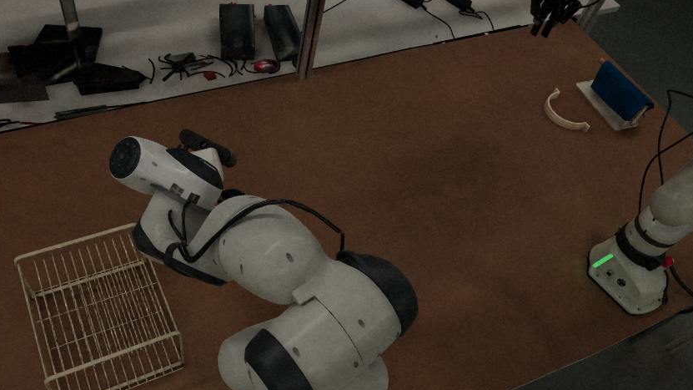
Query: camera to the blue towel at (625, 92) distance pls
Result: approx. 6.1 feet
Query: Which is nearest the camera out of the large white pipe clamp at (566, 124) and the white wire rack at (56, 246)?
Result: the white wire rack
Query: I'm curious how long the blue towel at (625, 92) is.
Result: approx. 0.7 feet
